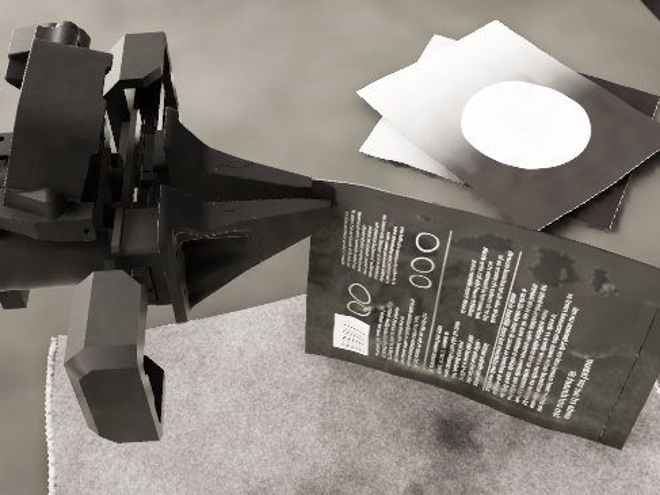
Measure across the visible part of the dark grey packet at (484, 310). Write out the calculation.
Real size ~ 14.7 cm
Edge pixels: (309, 255), (635, 358)
Size in pixels = sqrt((635 - 309)**2 + (358 - 255)**2) = 342 px
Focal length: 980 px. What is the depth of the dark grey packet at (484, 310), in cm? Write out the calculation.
Depth = focal length * real size / size in pixels = 980 * 14.7 / 342 = 42.1 cm
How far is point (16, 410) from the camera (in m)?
0.500
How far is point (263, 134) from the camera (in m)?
0.638
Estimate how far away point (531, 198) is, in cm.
57.1
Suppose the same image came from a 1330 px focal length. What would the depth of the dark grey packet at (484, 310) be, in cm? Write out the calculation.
Depth = focal length * real size / size in pixels = 1330 * 14.7 / 342 = 57.2 cm
